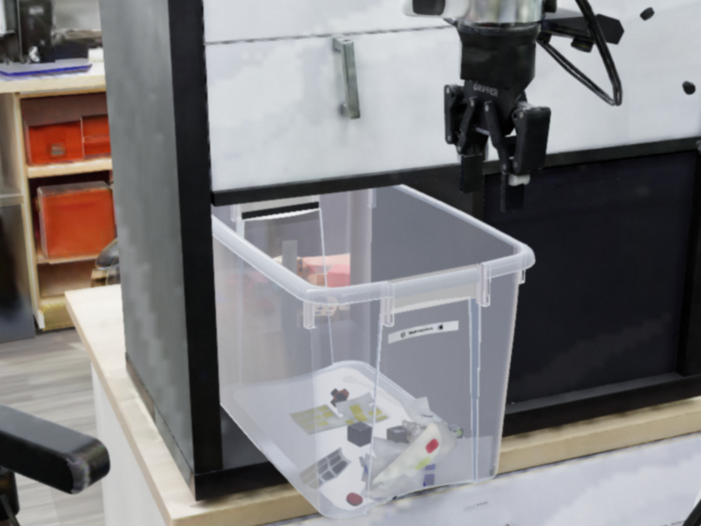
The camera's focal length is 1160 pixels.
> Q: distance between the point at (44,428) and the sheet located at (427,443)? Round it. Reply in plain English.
From the point at (44,428) to the sheet located at (427,443) it is 2 ft.
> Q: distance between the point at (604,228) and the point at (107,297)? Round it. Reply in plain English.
From the point at (604,228) to the point at (107,297) it is 3 ft.
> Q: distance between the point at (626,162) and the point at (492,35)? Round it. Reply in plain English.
From the point at (626,162) to the point at (492,35) it is 2 ft.
